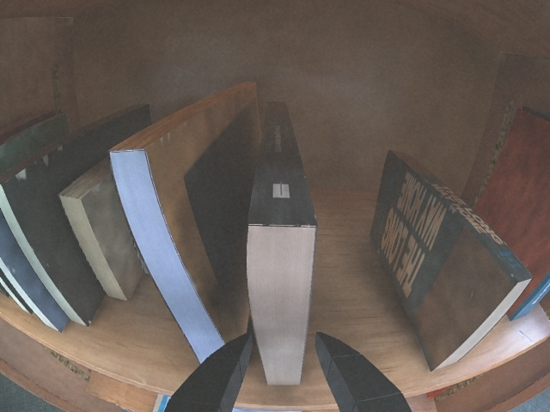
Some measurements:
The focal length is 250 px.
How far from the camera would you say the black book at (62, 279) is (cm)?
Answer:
The black book at (62, 279) sits about 12.6 cm away.
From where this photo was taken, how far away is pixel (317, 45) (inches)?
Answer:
It's roughly 10.6 in from the lens.
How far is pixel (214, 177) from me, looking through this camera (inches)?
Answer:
About 4.5 in from the camera.
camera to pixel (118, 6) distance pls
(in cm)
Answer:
22.4 cm from the camera.
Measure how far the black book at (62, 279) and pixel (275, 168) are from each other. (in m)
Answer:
Somewhere around 0.172 m.
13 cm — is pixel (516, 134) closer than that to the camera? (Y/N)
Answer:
N
